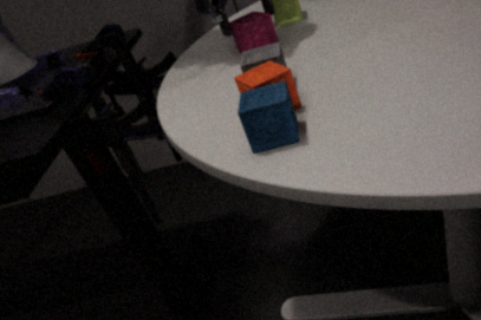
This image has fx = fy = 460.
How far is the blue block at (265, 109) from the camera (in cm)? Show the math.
Actual size: about 7.4 cm
Edge pixels: (259, 87), (276, 147)
Apparent size = sqrt((276 - 259)^2 + (147 - 87)^2) = 62 px
Distance = focal length * actual size / apparent size = 460 * 7.4 / 62 = 54.9 cm
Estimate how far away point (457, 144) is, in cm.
44.2
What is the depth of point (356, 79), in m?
0.613
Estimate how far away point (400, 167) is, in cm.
43.6
